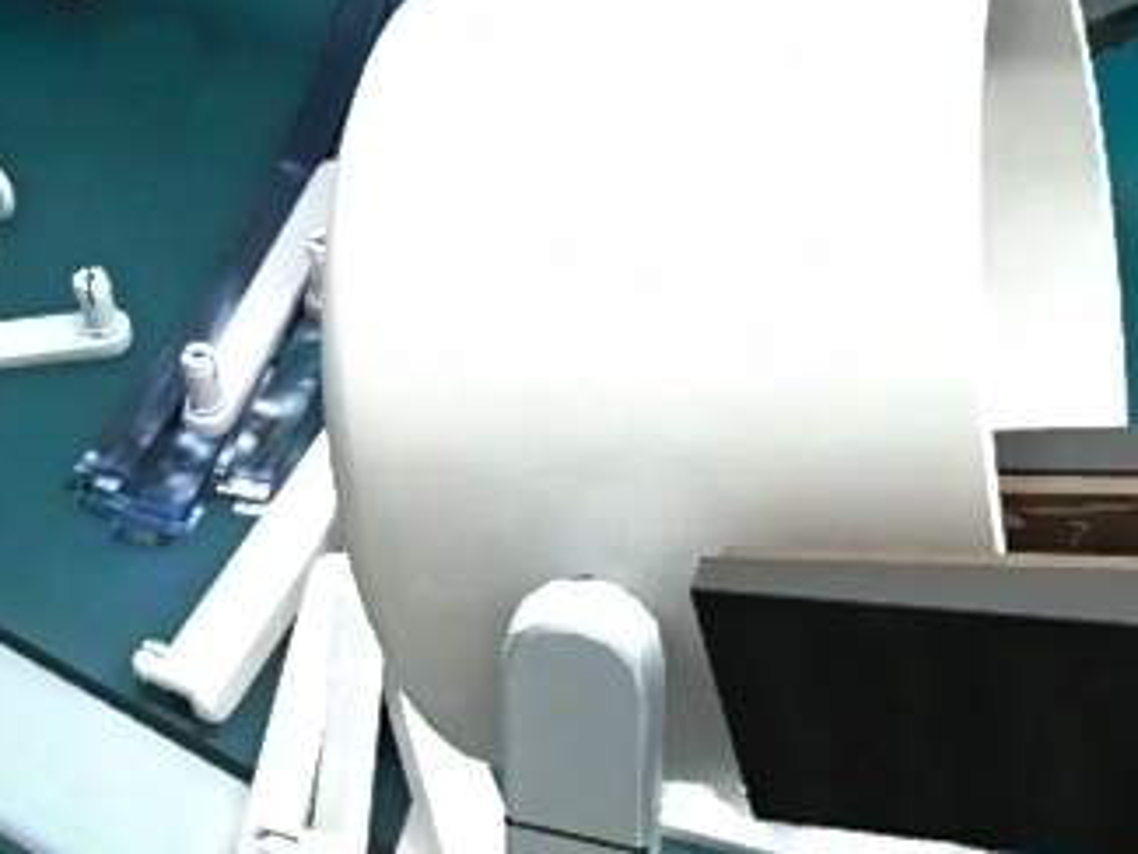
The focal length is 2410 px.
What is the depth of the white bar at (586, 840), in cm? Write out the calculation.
True size ~ 1.4 cm
Edge pixels: (504, 840), (657, 840)
Size in pixels = 657 - 504 = 153 px
Depth = focal length * true size / size in pixels = 2410 * 1.4 / 153 = 22.1 cm
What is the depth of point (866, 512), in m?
0.194
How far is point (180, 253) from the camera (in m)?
0.678
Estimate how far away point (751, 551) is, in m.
0.196
